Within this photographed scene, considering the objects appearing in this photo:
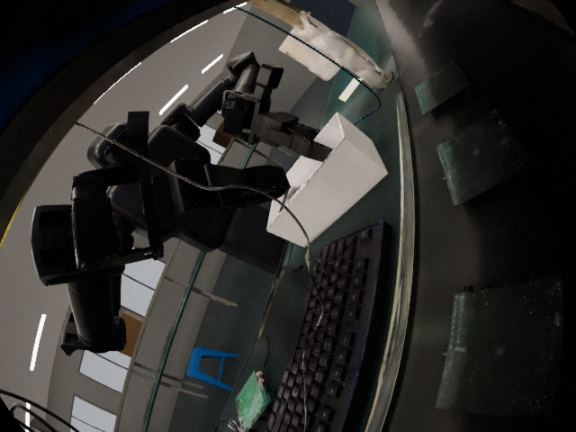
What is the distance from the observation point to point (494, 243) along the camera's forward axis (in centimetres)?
14.7

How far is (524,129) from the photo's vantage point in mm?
140

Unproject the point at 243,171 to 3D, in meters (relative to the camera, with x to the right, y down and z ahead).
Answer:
(-0.049, -0.049, 0.252)

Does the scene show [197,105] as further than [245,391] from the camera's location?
Yes

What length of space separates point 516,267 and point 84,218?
37.2 cm

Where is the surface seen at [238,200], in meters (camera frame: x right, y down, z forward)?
(-0.063, -0.020, 0.290)

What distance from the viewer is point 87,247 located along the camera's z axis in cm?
15.2

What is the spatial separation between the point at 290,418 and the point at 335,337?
12.2 cm

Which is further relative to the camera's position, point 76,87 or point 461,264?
point 461,264

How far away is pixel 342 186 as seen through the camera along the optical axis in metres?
0.35

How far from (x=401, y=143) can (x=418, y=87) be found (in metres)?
0.11

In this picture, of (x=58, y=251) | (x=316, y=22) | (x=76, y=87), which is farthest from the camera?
(x=316, y=22)

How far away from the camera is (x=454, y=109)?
0.815 feet

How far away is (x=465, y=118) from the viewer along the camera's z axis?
224mm

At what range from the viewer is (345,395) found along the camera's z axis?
0.577 feet

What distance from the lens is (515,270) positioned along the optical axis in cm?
12.0

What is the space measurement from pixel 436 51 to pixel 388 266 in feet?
1.45

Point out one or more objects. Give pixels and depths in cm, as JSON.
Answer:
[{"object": "white post padding", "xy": [336, 43], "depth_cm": 39.1}, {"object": "green circuit board", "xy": [445, 82], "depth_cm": 24.8}]
